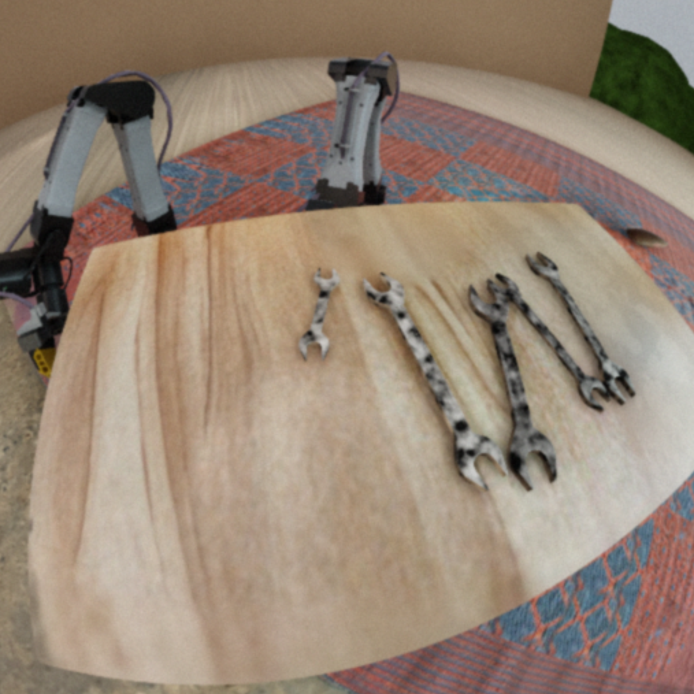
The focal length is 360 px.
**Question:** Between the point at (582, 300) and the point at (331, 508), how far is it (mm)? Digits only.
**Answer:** 296

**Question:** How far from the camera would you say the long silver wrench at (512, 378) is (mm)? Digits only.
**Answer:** 235

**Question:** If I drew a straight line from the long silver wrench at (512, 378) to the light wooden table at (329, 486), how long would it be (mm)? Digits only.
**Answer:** 145

